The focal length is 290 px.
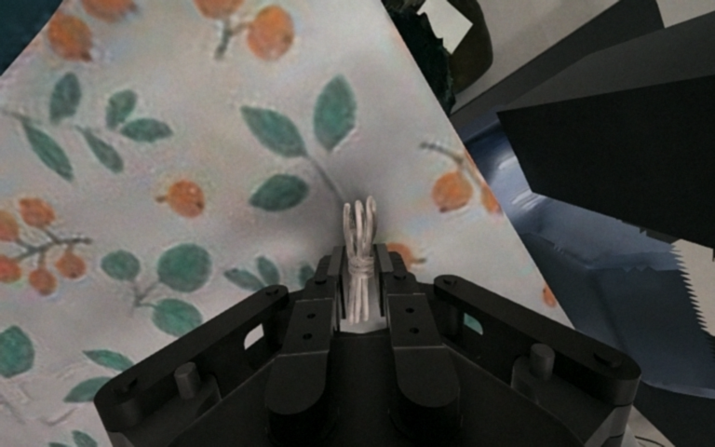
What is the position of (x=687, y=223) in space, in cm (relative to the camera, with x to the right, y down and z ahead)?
(26.8, 0.0, 23.2)

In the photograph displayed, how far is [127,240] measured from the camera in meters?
0.169

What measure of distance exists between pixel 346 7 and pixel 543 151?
0.331 metres

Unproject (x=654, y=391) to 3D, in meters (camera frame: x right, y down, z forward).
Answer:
(0.471, 0.267, 0.454)

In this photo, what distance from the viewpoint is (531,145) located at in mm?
381

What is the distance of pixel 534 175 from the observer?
1.363 ft

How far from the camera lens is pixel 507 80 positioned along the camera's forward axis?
0.651 metres

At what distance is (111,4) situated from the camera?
0.440ft

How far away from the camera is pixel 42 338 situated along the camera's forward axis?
0.189 metres

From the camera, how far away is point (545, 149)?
356 mm

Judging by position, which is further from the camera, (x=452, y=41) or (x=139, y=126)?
(x=452, y=41)

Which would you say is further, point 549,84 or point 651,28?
point 651,28

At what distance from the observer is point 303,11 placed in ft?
0.445

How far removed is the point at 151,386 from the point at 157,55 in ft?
0.490

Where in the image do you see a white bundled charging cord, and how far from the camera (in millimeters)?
[358, 263], 153 millimeters

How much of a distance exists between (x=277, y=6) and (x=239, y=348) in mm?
149

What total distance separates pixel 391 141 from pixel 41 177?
7.60 inches

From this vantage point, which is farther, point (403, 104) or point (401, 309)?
point (403, 104)
